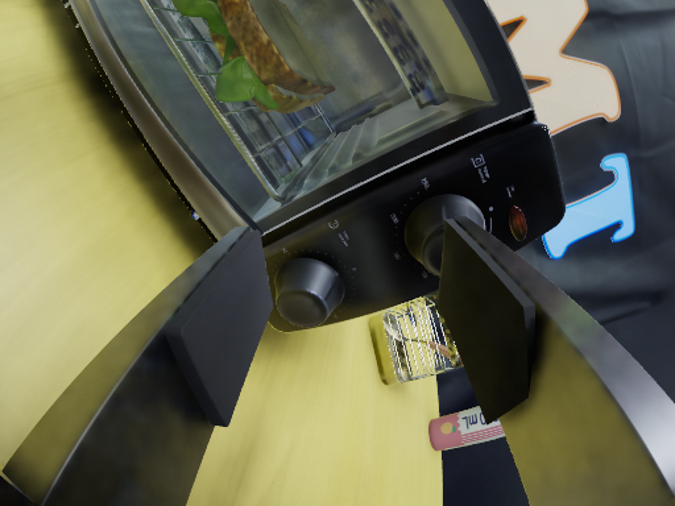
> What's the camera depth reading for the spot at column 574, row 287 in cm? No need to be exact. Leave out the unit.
65
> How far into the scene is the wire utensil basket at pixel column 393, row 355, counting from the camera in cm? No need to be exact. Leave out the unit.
41
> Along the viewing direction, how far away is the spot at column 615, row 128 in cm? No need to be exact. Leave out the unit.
42
